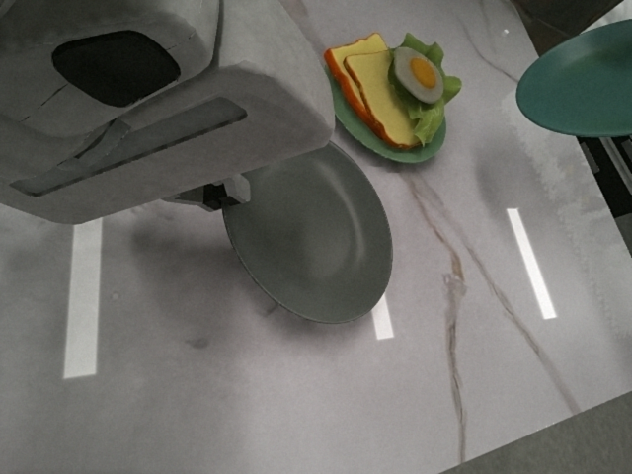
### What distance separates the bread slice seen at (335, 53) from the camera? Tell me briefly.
The bread slice seen at (335, 53) lies at roughly 40.4 centimetres from the camera.

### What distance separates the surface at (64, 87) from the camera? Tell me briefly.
The surface at (64, 87) lies at roughly 10.5 centimetres from the camera.

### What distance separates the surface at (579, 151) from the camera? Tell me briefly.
The surface at (579, 151) lies at roughly 62.0 centimetres from the camera.

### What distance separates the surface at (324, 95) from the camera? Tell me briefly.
The surface at (324, 95) lies at roughly 16.0 centimetres from the camera.

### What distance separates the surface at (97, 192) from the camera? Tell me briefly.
The surface at (97, 192) lies at roughly 19.5 centimetres from the camera.

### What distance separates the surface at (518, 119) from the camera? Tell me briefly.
The surface at (518, 119) lies at roughly 57.7 centimetres from the camera.

